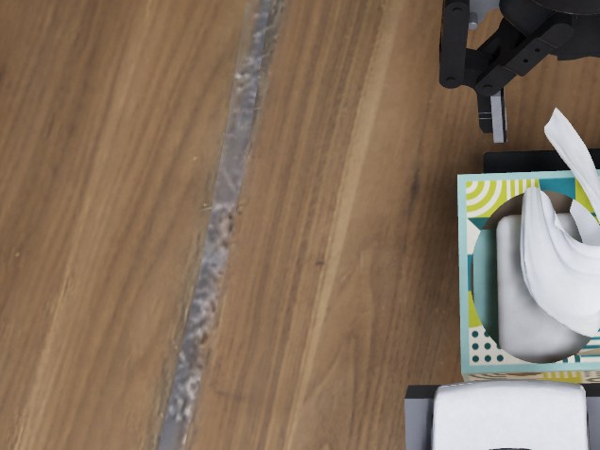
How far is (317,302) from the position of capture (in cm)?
139.2

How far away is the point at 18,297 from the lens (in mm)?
1421

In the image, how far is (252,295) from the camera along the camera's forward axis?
1.399m

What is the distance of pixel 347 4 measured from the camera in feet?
4.713

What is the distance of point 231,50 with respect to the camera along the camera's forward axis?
1.440 metres

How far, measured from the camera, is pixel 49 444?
4.576ft

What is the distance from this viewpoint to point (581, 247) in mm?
1126

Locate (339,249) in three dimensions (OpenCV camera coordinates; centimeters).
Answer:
(2.6, 1.6, 139.9)

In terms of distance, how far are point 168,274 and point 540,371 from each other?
343 mm

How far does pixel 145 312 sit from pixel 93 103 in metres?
0.150

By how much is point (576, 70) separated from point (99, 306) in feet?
1.154

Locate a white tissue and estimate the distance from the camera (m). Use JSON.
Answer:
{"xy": [555, 271], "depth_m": 1.146}

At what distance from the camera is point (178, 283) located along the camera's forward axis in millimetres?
1408

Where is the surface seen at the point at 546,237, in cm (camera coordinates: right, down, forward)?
(13.3, 0.7, 114.9)

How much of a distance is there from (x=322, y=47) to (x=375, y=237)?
0.136m
